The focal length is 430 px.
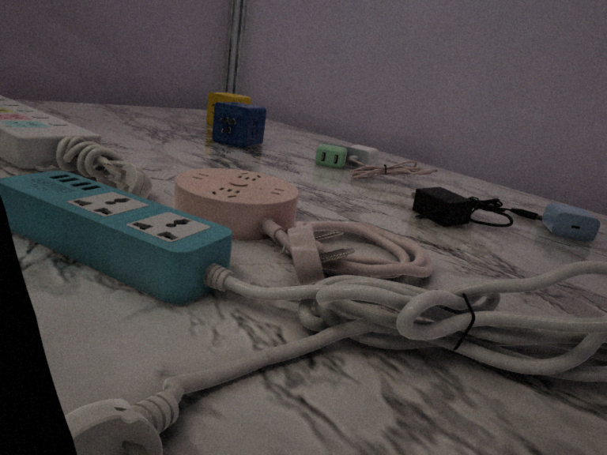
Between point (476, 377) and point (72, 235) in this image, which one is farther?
point (72, 235)

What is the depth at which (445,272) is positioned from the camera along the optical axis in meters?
0.324

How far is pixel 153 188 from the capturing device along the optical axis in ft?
1.339

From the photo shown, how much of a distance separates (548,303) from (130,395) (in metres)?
0.272

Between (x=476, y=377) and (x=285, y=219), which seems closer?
(x=476, y=377)

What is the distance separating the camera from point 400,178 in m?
0.624

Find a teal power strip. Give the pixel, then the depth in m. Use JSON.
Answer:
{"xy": [180, 266], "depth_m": 0.221}

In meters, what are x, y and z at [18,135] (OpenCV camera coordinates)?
(-0.259, -0.084, 0.394)

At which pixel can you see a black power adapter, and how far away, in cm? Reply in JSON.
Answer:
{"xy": [442, 201], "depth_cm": 42.6}

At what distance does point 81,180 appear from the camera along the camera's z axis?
301 mm

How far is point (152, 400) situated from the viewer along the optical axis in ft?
0.479

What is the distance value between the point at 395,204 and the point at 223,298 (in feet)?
0.950

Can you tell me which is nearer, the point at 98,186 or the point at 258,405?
the point at 258,405

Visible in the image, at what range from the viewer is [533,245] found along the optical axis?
1.376 feet

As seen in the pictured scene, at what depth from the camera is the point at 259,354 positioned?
188mm

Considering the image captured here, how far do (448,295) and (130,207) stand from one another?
7.48 inches

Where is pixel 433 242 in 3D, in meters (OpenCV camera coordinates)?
(0.115, 0.013, 0.384)

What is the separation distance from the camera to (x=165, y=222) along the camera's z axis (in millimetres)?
251

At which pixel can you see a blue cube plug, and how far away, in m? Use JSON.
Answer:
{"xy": [246, 133], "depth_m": 0.647}

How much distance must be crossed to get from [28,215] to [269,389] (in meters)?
0.192

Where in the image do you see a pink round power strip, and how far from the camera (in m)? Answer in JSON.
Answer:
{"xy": [231, 191], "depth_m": 0.334}
